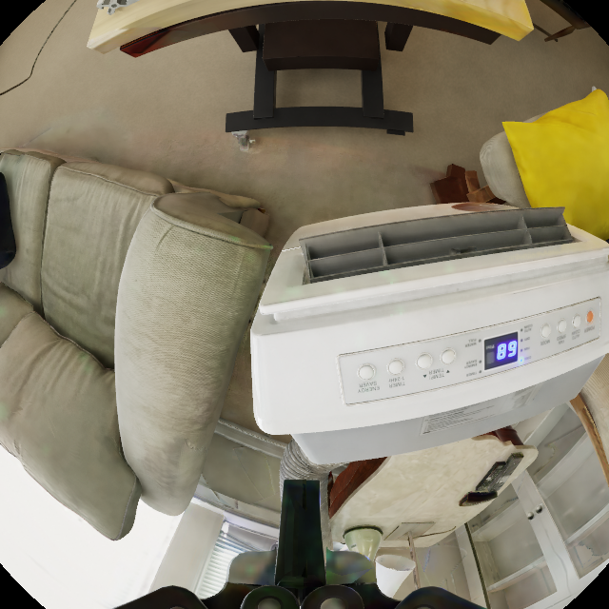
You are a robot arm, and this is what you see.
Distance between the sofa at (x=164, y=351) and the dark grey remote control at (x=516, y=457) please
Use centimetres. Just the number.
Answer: 93.3
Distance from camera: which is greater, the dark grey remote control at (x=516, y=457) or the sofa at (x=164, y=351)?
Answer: dark grey remote control
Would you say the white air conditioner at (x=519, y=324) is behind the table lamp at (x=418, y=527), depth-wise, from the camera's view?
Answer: no
